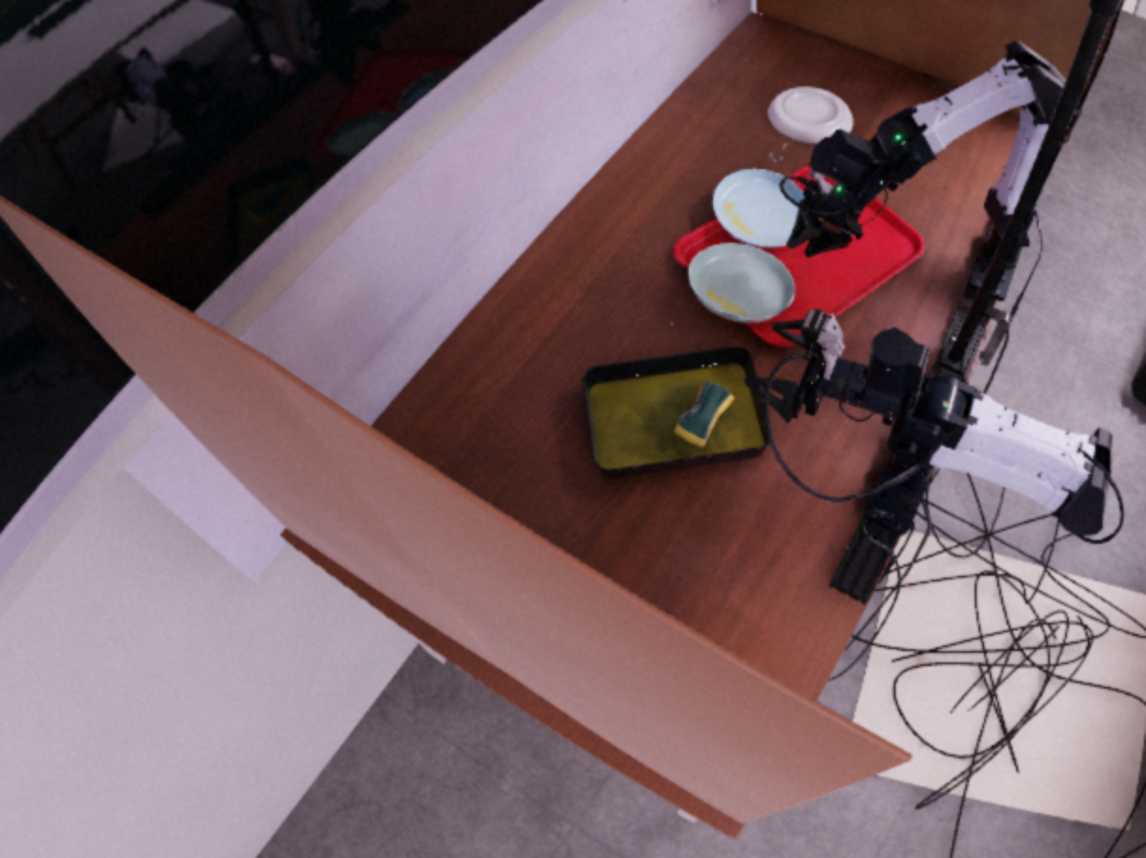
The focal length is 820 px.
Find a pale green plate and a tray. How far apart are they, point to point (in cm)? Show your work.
Pale green plate: pixel (742, 286), depth ≈ 137.0 cm
Tray: pixel (631, 411), depth ≈ 126.5 cm
Gap in the image plane ≈ 28.9 cm
Depth gap = 137.0 − 126.5 = 10.5 cm
Distance = √(gap in the image plane² + depth gap²) = √(28.9² + 10.5²) = 30.7 cm
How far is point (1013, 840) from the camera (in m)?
1.45
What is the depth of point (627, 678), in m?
0.50
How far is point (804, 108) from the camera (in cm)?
161.0
